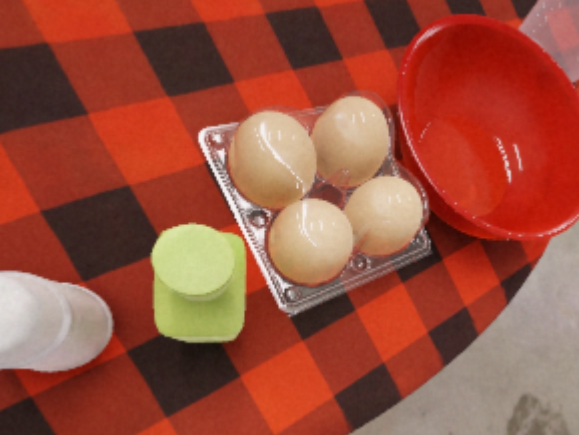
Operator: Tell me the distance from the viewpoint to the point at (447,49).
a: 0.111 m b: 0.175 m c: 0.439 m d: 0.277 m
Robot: d
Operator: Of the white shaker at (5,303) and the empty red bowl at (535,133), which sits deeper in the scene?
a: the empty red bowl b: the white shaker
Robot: a
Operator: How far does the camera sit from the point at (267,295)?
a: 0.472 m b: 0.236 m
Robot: b
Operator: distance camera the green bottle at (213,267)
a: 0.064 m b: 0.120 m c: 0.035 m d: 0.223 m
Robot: b
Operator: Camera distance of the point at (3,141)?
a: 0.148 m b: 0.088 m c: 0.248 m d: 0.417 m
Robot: c
